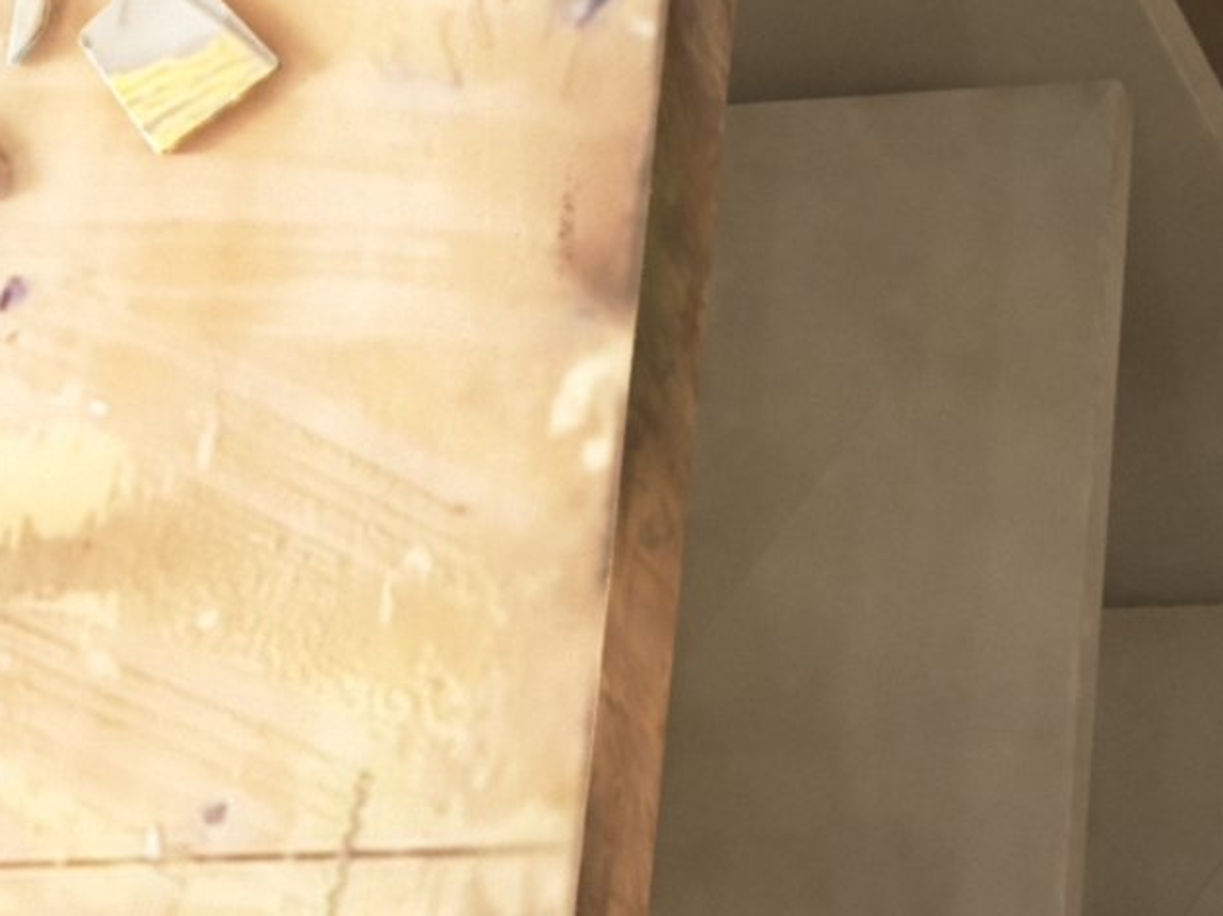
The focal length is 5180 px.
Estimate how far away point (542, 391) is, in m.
0.986
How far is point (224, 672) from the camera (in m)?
0.978
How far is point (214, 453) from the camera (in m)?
1.000
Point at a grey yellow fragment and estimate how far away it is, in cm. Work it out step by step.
Location: (193, 51)
Endpoints: (120, 98), (226, 6)
Size in pixels = sqrt((226 - 120)^2 + (98 - 6)^2) = 140 px
Real size ≈ 2.8 cm
Depth = focal length * real size / size in pixels = 5180 * 2.8 / 140 = 103.6 cm
